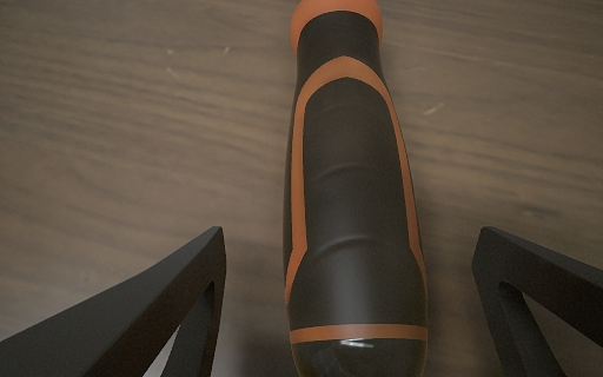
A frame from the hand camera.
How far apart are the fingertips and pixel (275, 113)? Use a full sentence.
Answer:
From the end effector fingertips to pixel (275, 113) it is 62 millimetres.
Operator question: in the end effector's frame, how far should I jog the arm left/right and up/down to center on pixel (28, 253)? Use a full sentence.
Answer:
To center pixel (28, 253) on the tool axis, the gripper moves 100 millimetres left and 15 millimetres down.
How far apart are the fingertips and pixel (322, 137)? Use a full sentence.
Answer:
From the end effector fingertips to pixel (322, 137) it is 30 millimetres.
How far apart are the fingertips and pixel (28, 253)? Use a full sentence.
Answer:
From the end effector fingertips to pixel (28, 253) it is 102 millimetres.
